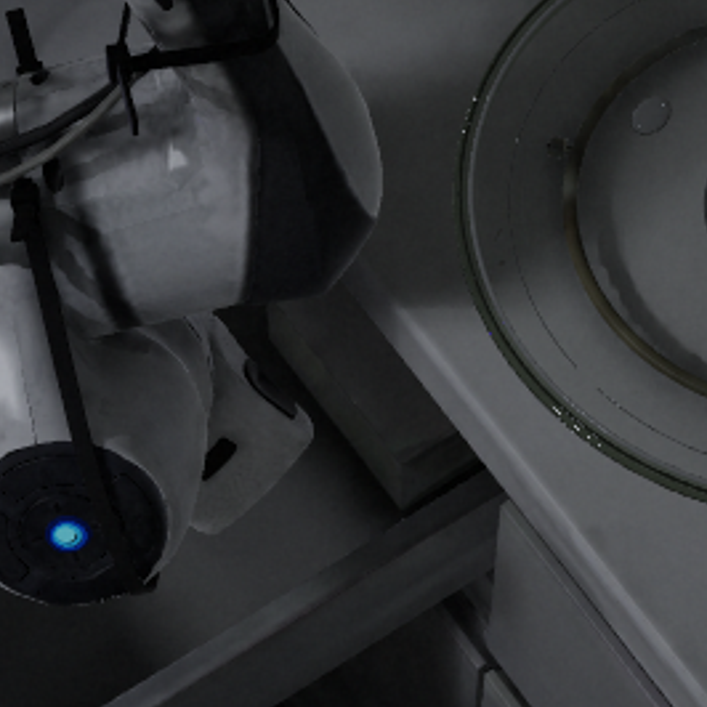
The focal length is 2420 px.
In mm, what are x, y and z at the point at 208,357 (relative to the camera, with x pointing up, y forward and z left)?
(-2, 936, 56)

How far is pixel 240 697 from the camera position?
1.03 m

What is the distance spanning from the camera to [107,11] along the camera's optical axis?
122.1 centimetres

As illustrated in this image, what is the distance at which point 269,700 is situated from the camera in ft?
3.46

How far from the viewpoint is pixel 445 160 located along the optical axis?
947mm

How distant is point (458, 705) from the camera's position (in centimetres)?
118.1

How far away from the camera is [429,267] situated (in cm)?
92.4

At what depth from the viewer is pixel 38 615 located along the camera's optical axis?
3.515 feet

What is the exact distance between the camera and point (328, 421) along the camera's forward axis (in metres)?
1.11

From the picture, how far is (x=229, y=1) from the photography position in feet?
2.47

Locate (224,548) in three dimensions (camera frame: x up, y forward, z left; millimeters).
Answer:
(-88, 1085, 58)
